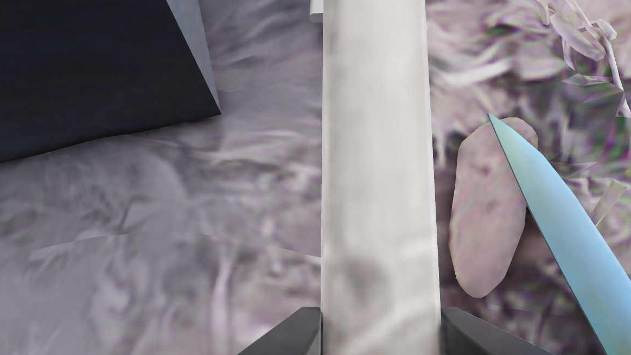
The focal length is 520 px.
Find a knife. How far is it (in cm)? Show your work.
Location: (600, 293)
Edges: (564, 278), (610, 248)
Apparent size = √((610 − 564)² + (278 − 248)²) = 55 px
Physical size ≈ 1.7 cm
Distance from the camera = focal length × physical size ÷ apparent size = 520 × 1.7 ÷ 55 = 16.1 cm
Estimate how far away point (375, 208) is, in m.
0.103
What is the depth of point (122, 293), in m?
0.175
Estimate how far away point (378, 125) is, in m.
0.108
